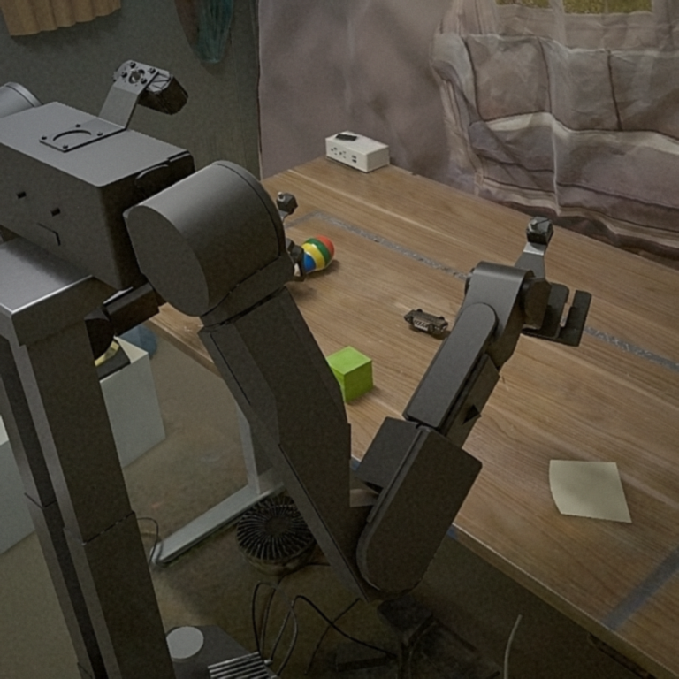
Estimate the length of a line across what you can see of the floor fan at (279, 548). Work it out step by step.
Real size: about 19.9 cm
Endpoints: (254, 505), (293, 572)
Apparent size = sqrt((293 - 254)^2 + (572 - 505)^2) = 78 px
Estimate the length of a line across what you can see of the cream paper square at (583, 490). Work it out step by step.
Real size: about 9.2 cm
Endpoints: (550, 489), (624, 492)
Apparent size = sqrt((624 - 550)^2 + (492 - 489)^2) = 74 px
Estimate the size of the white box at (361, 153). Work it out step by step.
Real size: about 15.9 cm
Endpoints: (325, 139), (388, 164)
Apparent size = sqrt((388 - 325)^2 + (164 - 139)^2) = 68 px
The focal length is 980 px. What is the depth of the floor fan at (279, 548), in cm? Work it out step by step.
Distance = focal length * real size / apparent size = 980 * 19.9 / 78 = 250.0 cm
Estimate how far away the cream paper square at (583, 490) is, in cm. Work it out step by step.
Distance = focal length * real size / apparent size = 980 * 9.2 / 74 = 121.8 cm
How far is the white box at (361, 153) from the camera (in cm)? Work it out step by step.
Distance = focal length * real size / apparent size = 980 * 15.9 / 68 = 229.1 cm
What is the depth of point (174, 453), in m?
2.753
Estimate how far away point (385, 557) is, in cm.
97.5
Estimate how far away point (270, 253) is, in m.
0.941
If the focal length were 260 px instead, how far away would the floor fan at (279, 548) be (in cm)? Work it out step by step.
Distance = focal length * real size / apparent size = 260 * 19.9 / 78 = 66.3 cm
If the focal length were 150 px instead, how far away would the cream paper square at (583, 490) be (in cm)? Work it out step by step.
Distance = focal length * real size / apparent size = 150 * 9.2 / 74 = 18.6 cm
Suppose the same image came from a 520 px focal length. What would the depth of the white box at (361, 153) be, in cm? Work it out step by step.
Distance = focal length * real size / apparent size = 520 * 15.9 / 68 = 121.6 cm
